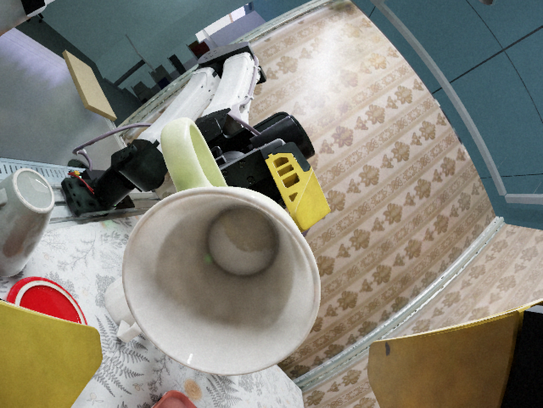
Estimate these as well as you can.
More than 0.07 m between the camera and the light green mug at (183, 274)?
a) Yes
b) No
a

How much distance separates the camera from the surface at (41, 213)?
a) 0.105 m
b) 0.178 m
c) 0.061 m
b

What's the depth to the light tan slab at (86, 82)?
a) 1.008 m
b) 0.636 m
b

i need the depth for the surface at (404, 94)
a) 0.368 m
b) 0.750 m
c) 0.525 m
b

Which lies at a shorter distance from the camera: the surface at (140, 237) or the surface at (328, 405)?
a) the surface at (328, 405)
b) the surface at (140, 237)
b

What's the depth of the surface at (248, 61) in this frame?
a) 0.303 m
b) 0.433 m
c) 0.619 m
b

